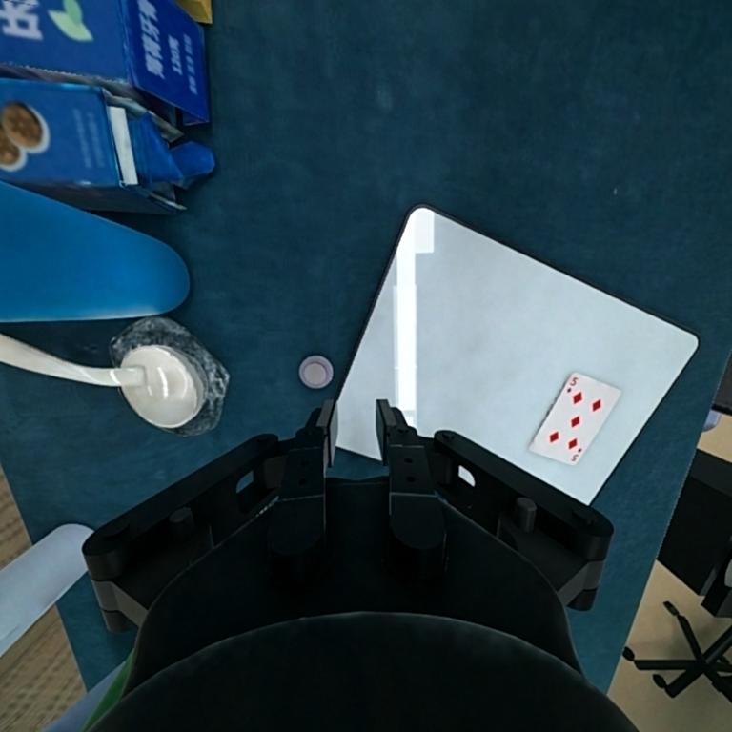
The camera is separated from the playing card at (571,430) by 25 cm.
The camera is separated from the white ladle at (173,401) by 23 cm.
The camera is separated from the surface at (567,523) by 7 cm.
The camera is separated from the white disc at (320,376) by 23 cm.
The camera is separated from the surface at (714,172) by 21 cm.
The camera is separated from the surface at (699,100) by 20 cm.
